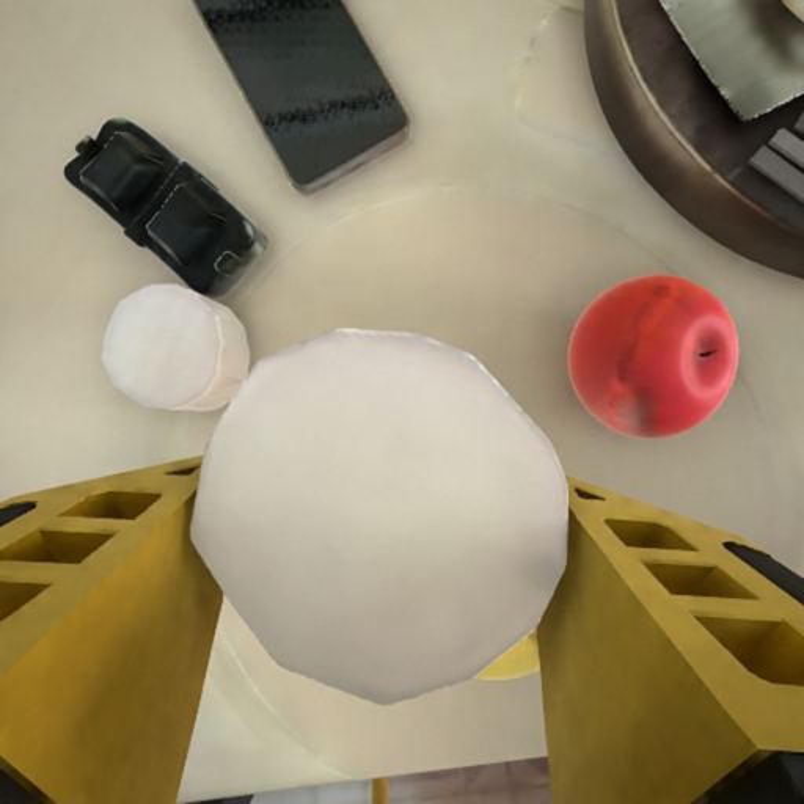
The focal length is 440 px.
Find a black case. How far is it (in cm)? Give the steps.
Location: (175, 197)
Endpoints: (84, 135), (244, 275)
Apparent span = √((244 − 84)² + (275 − 135)²) = 213 px
Physical span ≈ 11.5 cm
Distance = focal length × physical span ÷ apparent span = 440 × 11.5 ÷ 213 = 23.8 cm
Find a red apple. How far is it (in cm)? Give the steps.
Location: (635, 332)
Endpoints: (653, 275), (653, 438)
Apparent span = 438 − 275 = 163 px
Physical span ≈ 7.1 cm
Distance = focal length × physical span ÷ apparent span = 440 × 7.1 ÷ 163 = 19.2 cm
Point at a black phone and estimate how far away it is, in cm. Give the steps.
Location: (306, 77)
Endpoints: (245, 101), (365, 36)
Apparent span = √((365 − 245)² + (101 − 36)²) = 136 px
Physical span ≈ 7.9 cm
Distance = focal length × physical span ÷ apparent span = 440 × 7.9 ÷ 136 = 25.6 cm
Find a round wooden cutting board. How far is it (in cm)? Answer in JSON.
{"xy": [669, 121], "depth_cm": 21.3}
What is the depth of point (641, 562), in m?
0.061
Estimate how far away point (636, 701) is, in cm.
5.1
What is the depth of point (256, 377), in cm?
6.9
